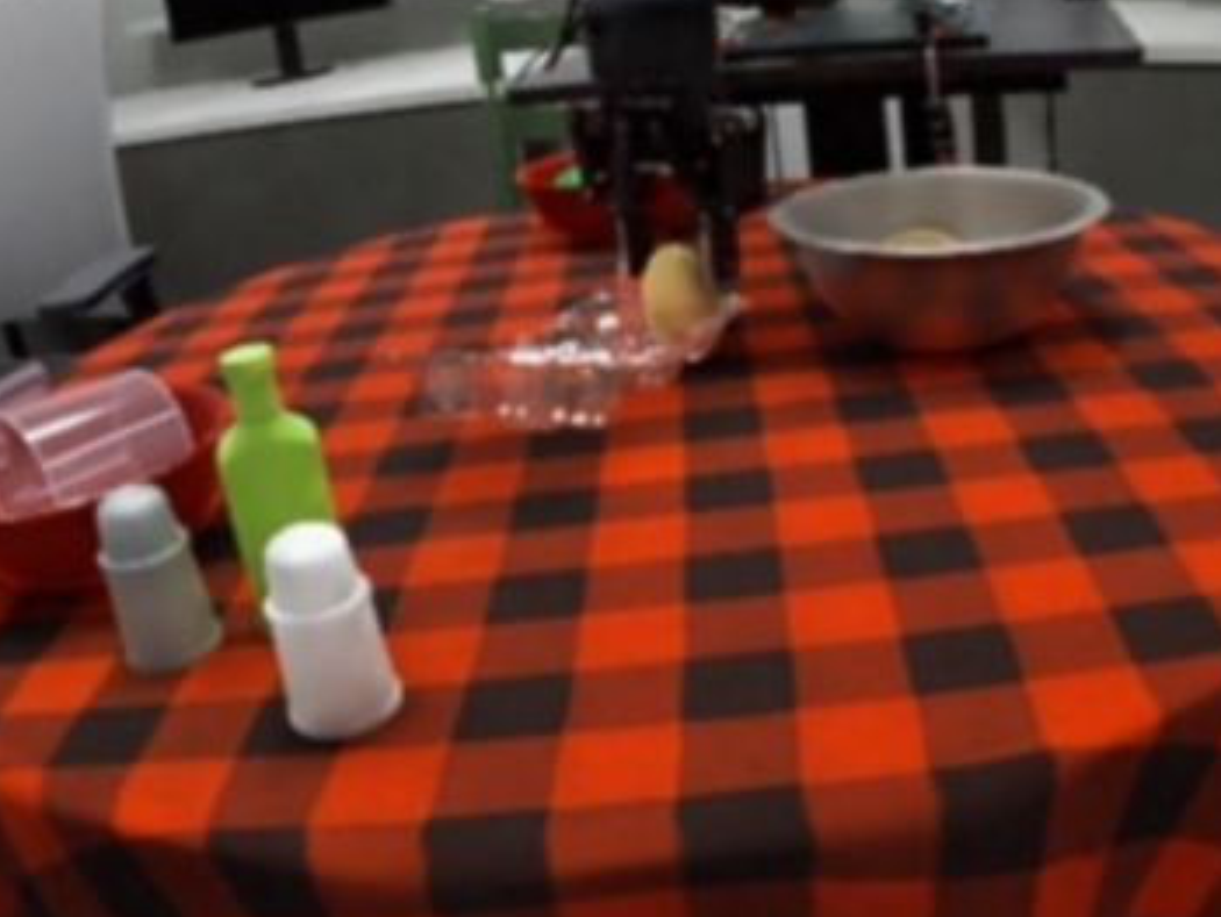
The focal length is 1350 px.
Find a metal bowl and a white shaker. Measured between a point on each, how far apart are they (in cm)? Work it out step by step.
Metal bowl: at (1009, 249), depth ≈ 67.0 cm
White shaker: at (361, 685), depth ≈ 46.7 cm
Gap in the image plane ≈ 35.4 cm
Depth gap = 67.0 - 46.7 = 20.3 cm
Distance = √(gap in the image plane² + depth gap²) = √(35.4² + 20.3²) = 40.8 cm
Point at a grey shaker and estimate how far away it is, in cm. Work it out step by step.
Position in the image: (134, 524)
Edges: (118, 489), (183, 669)
Size in pixels = √((183 - 118)² + (669 - 489)²) = 191 px
True size ≈ 7.8 cm
Depth = focal length × true size / size in pixels = 1350 × 7.8 / 191 = 55.1 cm
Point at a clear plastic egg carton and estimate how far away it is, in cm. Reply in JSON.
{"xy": [549, 395], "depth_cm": 62.9}
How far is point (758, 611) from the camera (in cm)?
51.2
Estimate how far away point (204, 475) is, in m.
0.611
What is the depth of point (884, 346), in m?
0.757
